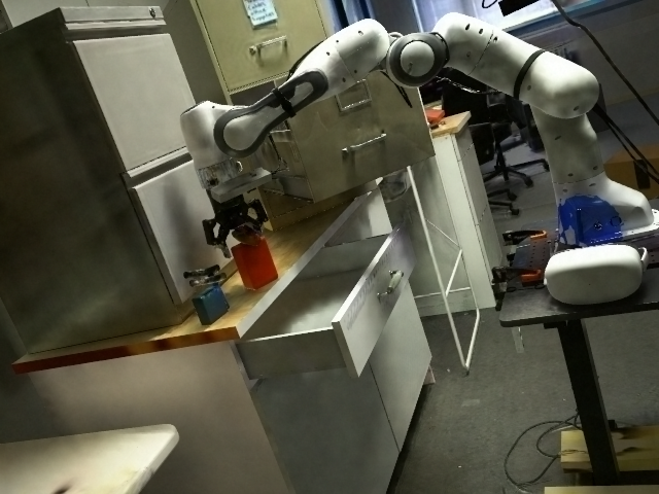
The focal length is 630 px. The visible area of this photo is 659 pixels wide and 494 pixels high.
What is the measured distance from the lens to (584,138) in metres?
1.35

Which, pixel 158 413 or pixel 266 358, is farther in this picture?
pixel 158 413

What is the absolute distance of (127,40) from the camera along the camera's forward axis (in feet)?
4.58

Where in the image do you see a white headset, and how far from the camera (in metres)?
[588,286], 1.209 metres

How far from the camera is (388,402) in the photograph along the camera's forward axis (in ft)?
6.64

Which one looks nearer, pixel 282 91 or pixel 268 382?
pixel 282 91

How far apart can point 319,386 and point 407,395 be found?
0.68m

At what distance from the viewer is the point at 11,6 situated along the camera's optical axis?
1.79 m

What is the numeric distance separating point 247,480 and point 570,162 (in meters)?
1.00

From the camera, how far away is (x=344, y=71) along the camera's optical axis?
51.79 inches

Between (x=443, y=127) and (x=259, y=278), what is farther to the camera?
(x=443, y=127)

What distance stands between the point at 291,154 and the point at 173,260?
1.382 ft

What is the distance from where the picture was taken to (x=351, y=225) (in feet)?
6.67

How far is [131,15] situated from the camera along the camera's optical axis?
1.43 metres

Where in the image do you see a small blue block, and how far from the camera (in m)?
[208,300], 1.324 m

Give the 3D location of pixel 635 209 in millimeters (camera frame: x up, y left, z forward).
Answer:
(80, -653, 1350)

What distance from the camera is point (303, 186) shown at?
5.281ft

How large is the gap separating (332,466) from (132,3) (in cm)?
179.3

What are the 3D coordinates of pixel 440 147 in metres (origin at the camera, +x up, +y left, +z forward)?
(0.455, -0.506, 2.895)
